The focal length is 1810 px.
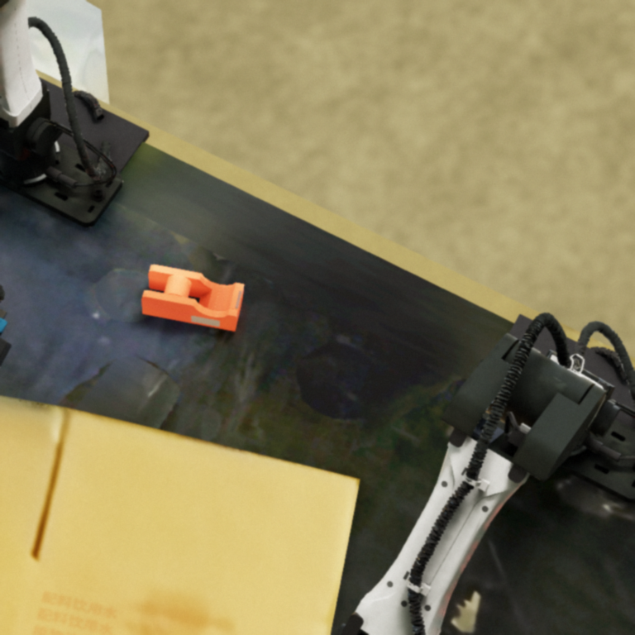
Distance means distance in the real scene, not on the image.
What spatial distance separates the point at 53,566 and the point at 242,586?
0.571 ft

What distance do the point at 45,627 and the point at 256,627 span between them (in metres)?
0.191

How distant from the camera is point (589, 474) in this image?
5.777 feet

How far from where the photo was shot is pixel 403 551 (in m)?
1.389

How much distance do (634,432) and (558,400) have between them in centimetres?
42.7

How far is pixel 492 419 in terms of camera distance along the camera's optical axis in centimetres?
133.3

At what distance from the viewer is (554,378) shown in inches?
55.14

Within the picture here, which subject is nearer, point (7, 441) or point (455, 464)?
point (455, 464)

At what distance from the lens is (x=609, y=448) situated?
1.775 meters

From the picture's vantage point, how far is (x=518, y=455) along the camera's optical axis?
1.343m

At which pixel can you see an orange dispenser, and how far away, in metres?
(151,298), 1.797 metres

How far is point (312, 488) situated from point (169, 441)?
143 mm

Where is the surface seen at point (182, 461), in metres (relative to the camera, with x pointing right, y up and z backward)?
(-0.127, -0.136, -1.705)

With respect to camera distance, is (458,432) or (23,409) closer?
(458,432)

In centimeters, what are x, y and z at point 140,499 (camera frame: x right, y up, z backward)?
(-16.5, -16.9, -168.0)

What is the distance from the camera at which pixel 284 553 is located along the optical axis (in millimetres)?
1689

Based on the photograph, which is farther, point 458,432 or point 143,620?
point 143,620

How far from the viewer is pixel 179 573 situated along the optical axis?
165.8 cm
